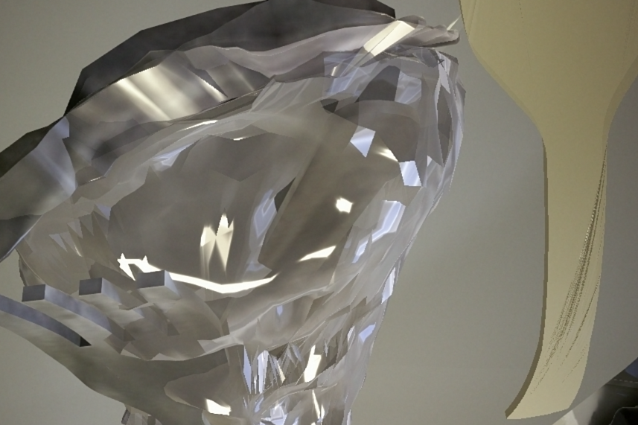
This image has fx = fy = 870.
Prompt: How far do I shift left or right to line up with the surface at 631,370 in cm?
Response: 8.5 right

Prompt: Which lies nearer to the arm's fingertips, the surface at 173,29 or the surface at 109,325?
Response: surface at 109,325

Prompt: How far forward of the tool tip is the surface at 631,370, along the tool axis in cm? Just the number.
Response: 7.0

